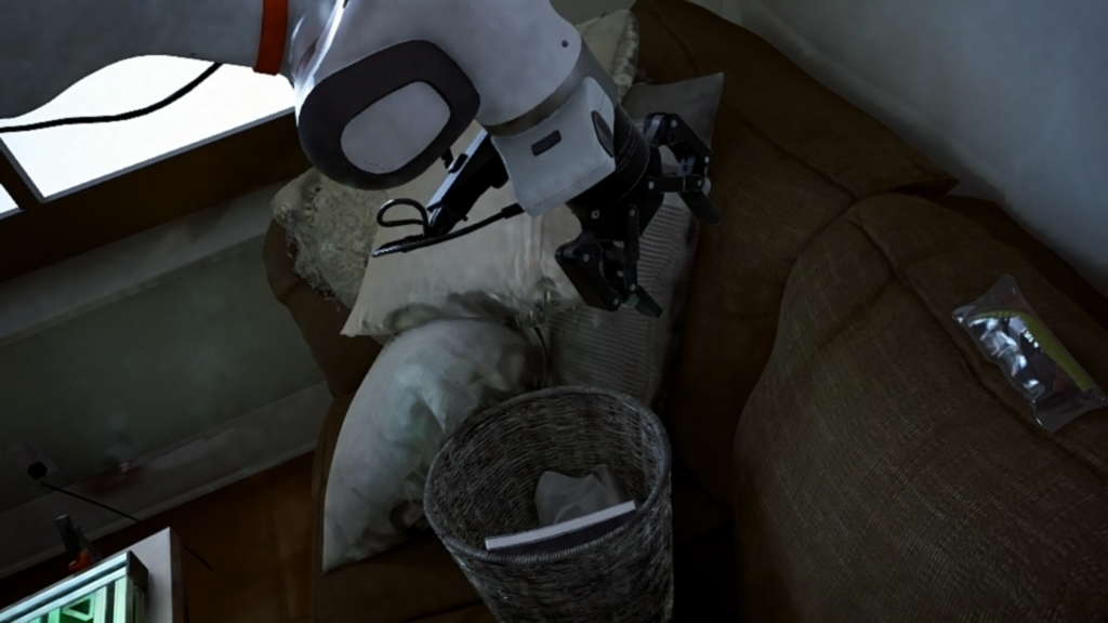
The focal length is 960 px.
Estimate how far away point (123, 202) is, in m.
2.197
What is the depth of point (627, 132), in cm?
64.8
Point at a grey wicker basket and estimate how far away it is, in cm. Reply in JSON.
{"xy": [551, 596], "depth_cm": 97.0}
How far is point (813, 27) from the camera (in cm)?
135.2
